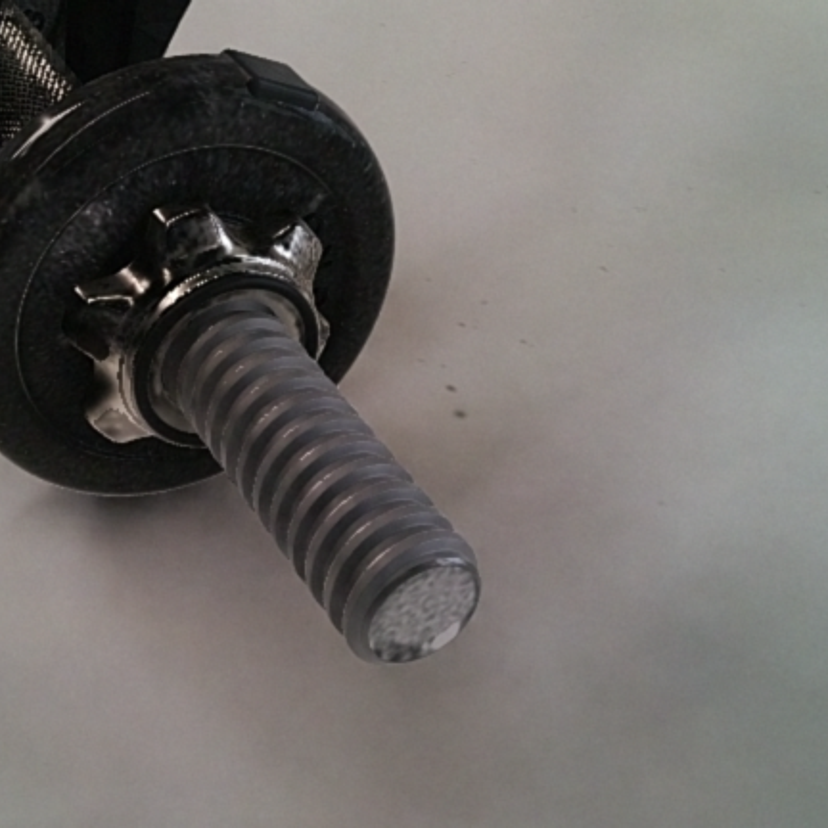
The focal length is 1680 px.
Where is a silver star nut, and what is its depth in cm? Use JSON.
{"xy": [144, 296], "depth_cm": 30.0}
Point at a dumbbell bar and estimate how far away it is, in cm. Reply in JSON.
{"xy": [324, 518], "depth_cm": 26.5}
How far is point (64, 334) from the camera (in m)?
0.32
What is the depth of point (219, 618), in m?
0.32
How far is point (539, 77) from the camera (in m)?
0.53
